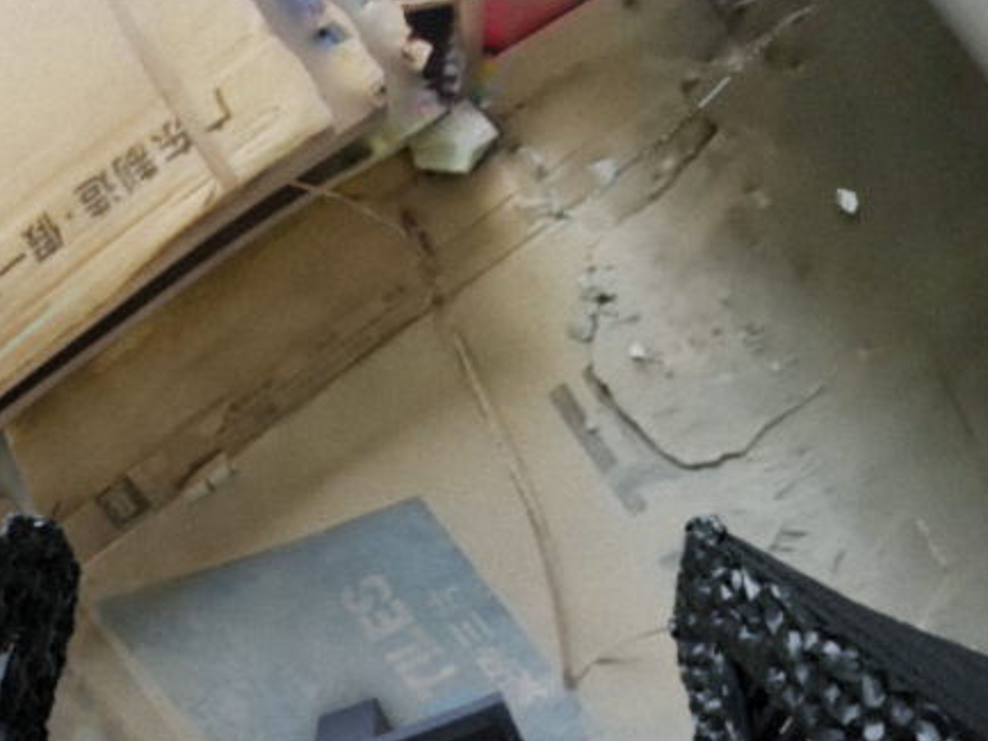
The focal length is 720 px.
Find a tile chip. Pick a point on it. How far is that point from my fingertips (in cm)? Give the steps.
Where the fingertips would meet: at (369, 566), depth ≈ 9.9 cm
Tile chip: at (427, 149), depth ≈ 43.2 cm
Forward = object depth - fingertip depth = 43.2 - 9.9 = 33.3 cm
Right of the fingertips ≈ 2.2 cm
Down from the fingertips ≈ -13.7 cm
Straight-line distance = √(forward² + right² + down²) = √(33.3² + 2.2² + (-13.7)²) = 36.1 cm
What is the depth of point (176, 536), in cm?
44.3
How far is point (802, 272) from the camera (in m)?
0.440
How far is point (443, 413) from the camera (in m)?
0.441
